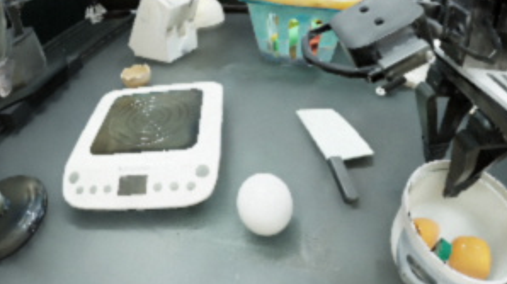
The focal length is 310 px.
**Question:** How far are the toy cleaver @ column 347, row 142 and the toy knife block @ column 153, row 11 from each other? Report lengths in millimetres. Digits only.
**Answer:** 352

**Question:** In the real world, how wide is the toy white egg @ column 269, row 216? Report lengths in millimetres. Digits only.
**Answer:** 42

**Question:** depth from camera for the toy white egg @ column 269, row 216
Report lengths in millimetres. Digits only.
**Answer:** 223

